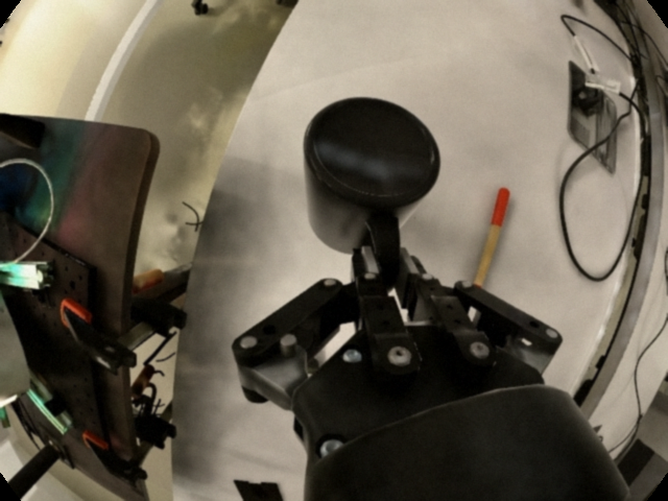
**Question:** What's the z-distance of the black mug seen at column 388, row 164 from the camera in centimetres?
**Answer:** Estimated at 14.9 centimetres.

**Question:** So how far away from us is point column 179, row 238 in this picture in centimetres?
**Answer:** Depth: 100.9 centimetres.

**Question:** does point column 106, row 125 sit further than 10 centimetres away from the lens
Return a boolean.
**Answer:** true

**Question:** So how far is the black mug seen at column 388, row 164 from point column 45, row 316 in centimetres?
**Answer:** About 39.5 centimetres.

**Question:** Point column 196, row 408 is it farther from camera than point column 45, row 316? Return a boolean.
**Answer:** true

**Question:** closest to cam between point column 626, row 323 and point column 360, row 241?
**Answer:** Point column 360, row 241 is nearer the lens.

